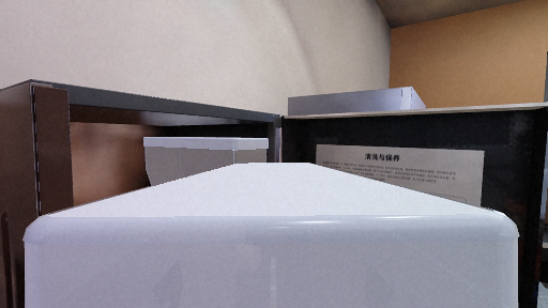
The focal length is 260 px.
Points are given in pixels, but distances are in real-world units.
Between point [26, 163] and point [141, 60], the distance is 71 centimetres.
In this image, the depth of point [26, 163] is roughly 17 centimetres.
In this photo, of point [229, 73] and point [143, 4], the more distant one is point [229, 73].
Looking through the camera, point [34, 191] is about 17 centimetres away.
